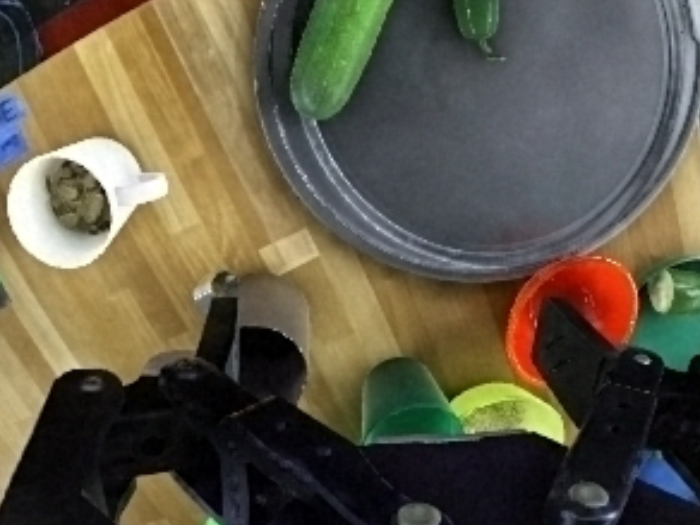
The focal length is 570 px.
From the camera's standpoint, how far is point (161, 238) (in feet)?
1.340

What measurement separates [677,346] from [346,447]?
1.700 feet

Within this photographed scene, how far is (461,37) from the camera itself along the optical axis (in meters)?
0.371

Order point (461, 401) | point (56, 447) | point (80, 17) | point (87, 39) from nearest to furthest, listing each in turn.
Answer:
1. point (56, 447)
2. point (87, 39)
3. point (461, 401)
4. point (80, 17)

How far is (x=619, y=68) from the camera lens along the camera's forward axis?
0.388m

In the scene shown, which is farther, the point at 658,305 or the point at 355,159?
the point at 658,305

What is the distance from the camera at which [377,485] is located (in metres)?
0.078

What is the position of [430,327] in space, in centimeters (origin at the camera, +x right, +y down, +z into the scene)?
(6.5, 5.2, 45.6)

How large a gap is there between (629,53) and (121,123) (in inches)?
15.22

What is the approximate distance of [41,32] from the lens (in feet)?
3.266

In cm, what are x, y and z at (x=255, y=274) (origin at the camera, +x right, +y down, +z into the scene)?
(-7.0, 0.9, 41.6)

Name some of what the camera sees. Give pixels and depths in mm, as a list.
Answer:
- long green zucchini (351, 27): 324 mm
- small green chilli pepper (471, 15): 343 mm
- white cup (111, 161): 337 mm
- lime-green bowl (540, 415): 480 mm

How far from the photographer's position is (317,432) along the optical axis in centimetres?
8.8

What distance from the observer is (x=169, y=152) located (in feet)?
1.263

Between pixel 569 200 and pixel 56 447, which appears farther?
pixel 569 200

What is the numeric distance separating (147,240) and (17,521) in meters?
0.364

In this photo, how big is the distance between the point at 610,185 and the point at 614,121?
52 mm

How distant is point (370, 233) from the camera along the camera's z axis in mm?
409
